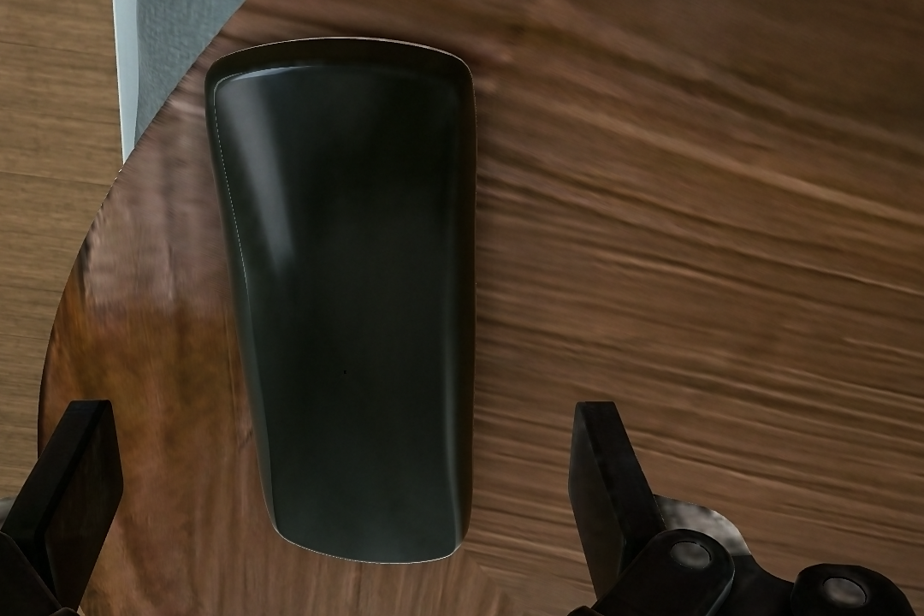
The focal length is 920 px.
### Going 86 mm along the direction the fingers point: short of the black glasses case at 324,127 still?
no

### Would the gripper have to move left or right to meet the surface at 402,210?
For the surface at 402,210, it's right.

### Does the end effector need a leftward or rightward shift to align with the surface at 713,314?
Right, no doubt.

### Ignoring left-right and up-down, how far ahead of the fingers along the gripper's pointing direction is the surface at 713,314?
About 68 mm, forward only.

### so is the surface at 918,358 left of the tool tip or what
no

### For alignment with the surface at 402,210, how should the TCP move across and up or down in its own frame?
The in-plane displacement from the gripper axis to the surface at 402,210 amounts to 12 mm right and 28 mm up.

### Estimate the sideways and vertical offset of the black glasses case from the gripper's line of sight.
5 mm left and 46 mm up, then it's aligned.

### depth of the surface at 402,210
Close to 204 mm.

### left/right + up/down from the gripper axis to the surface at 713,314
The sideways and vertical offset from the gripper's axis to the surface at 713,314 is 98 mm right and 15 mm down.

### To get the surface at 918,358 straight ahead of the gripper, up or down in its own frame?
For pointing at the surface at 918,358, the required vertical shift in the tool frame is down.

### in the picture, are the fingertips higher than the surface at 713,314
No.

